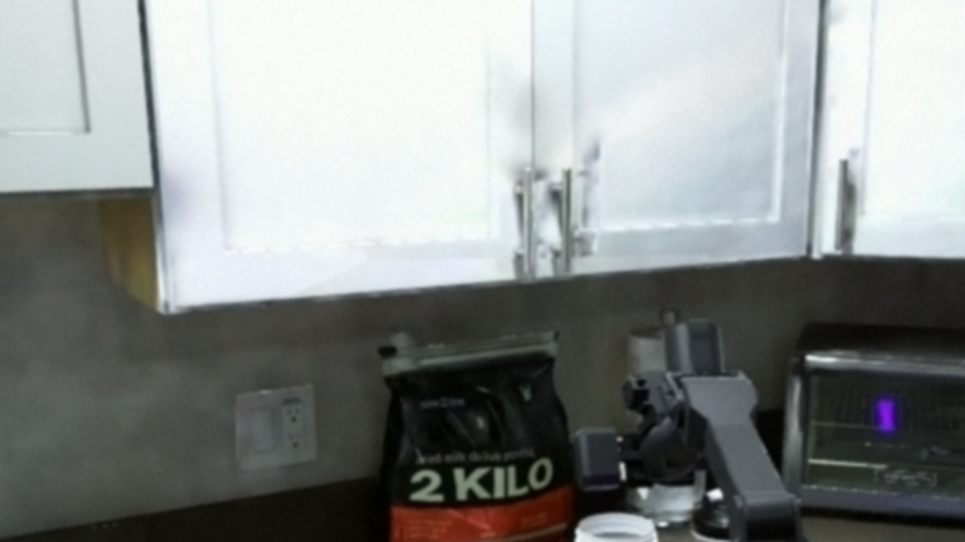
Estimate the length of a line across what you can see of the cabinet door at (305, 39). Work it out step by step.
True span: about 45.0 cm
Opposite edges: (148, 41), (531, 37)
Apparent span = sqrt((531 - 148)^2 + (41 - 37)^2) = 383 px
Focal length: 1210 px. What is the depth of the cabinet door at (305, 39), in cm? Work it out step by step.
Distance = focal length * true span / apparent span = 1210 * 45.0 / 383 = 142.2 cm
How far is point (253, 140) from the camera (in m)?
1.322
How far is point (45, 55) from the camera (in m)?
1.198
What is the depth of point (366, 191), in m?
1.403
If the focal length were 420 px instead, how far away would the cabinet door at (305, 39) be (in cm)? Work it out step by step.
Distance = focal length * true span / apparent span = 420 * 45.0 / 383 = 49.3 cm
